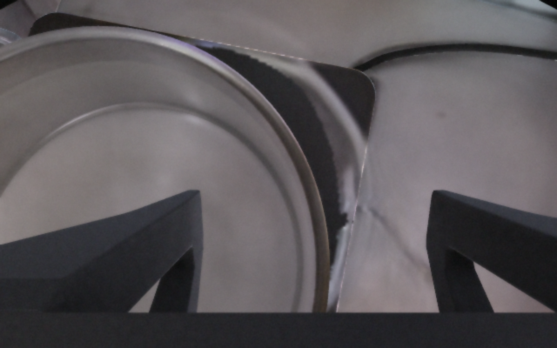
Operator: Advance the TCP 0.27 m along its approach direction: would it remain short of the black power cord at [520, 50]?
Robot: Yes
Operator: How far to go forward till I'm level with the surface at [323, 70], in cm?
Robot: I'd say 34.4 cm.
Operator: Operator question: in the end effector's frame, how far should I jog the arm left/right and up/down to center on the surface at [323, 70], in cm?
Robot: Aligning the claw with the surface at [323, 70] in the tool frame takes 2.7 cm right and 7.0 cm down.
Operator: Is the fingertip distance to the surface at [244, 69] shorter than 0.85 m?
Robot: Yes
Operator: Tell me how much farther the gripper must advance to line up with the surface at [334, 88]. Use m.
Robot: It's 0.335 m.
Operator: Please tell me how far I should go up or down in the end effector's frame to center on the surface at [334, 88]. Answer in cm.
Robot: The TCP, moving up or down in gripper coordinates to center on the surface at [334, 88], needs to go 8.2 cm down.
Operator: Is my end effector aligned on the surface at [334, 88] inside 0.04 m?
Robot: No
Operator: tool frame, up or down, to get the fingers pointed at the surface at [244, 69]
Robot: In the tool frame, the vertical direction toward the surface at [244, 69] is down.
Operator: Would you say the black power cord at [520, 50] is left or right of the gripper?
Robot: For the black power cord at [520, 50], it's right.
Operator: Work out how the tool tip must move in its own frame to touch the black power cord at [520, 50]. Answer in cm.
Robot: It's 19.7 cm right, 6.7 cm down and 39.0 cm forward.
